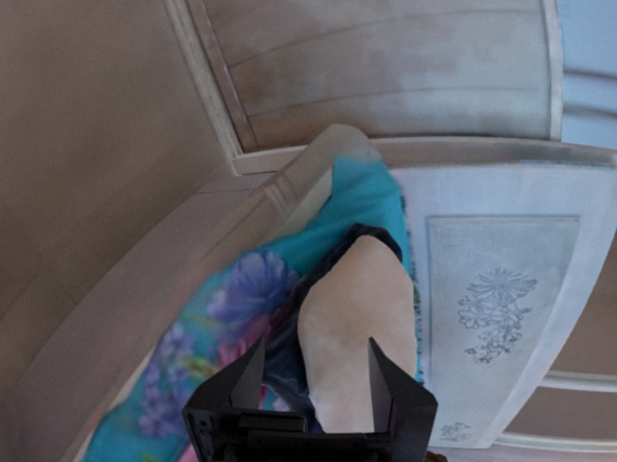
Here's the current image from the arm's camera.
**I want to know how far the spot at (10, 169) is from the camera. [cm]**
Roughly 35.5 cm

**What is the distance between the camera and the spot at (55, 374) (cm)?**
Roughly 30.8 cm

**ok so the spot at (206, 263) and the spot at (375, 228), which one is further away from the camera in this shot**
The spot at (375, 228)

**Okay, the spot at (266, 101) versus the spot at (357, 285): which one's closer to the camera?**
The spot at (357, 285)

